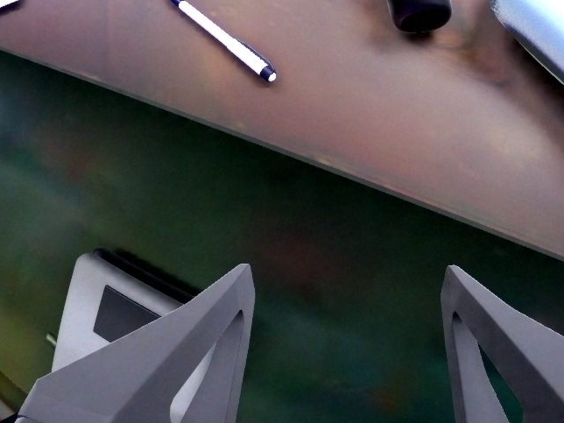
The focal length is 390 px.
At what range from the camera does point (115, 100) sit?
47.63 inches

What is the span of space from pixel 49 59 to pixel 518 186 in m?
0.411

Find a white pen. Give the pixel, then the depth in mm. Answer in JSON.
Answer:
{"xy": [208, 28], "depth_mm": 266}

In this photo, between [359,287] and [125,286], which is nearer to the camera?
[125,286]

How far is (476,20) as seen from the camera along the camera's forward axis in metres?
0.241

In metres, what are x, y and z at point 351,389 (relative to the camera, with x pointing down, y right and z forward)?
(0.527, 0.191, 1.047)

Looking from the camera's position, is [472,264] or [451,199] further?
[472,264]

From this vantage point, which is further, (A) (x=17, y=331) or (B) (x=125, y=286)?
(A) (x=17, y=331)

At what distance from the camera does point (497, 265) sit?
99.3 cm

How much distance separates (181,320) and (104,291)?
3.331ft

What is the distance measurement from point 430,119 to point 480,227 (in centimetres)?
8.7

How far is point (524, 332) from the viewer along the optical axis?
6.4 cm

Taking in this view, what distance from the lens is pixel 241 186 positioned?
1123 mm

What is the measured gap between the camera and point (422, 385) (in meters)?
1.014

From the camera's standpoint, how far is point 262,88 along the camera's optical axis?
265 mm

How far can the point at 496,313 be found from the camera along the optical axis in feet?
0.244

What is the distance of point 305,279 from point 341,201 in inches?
9.59

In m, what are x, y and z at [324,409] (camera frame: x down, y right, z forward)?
(0.597, 0.112, 1.057)
